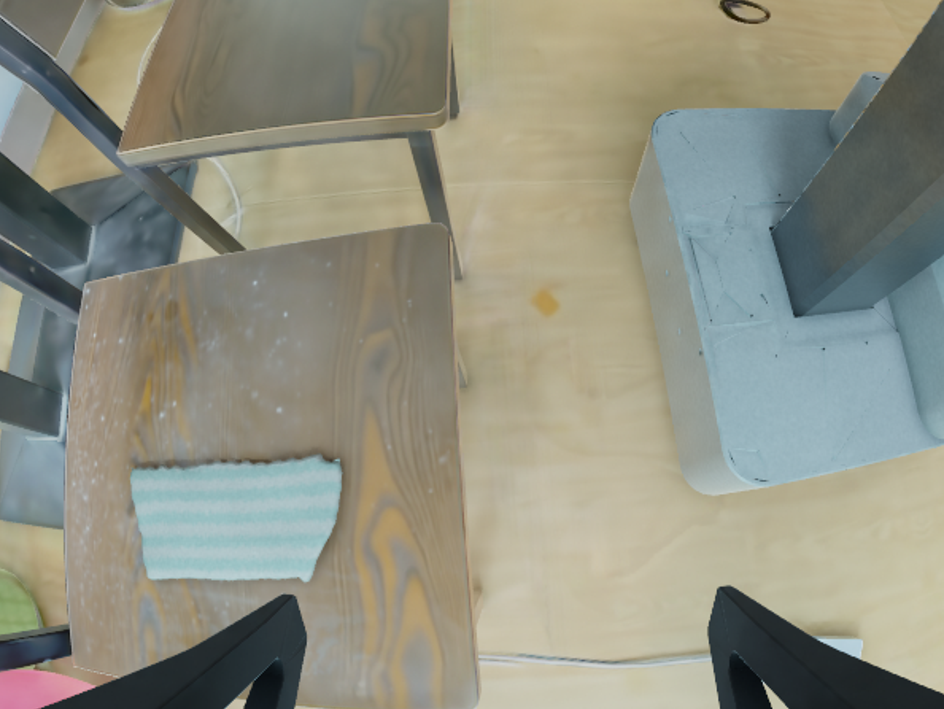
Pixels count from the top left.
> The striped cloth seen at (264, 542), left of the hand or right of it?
Pretty sure it's left.
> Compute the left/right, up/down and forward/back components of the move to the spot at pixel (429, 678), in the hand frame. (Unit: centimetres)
6cm to the left, 26cm down and 20cm forward.
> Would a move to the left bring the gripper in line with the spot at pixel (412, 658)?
Yes
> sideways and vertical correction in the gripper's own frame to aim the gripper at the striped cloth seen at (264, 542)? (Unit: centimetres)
It's 19cm to the left and 18cm down.
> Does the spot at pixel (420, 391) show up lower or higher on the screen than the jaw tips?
The spot at pixel (420, 391) is higher in the image.
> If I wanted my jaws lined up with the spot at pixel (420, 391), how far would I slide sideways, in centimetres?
About 7cm to the left.
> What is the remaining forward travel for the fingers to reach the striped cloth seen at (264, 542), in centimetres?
25cm from the fingertips.
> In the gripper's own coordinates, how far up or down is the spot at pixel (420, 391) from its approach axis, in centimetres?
You'd move 8cm down.
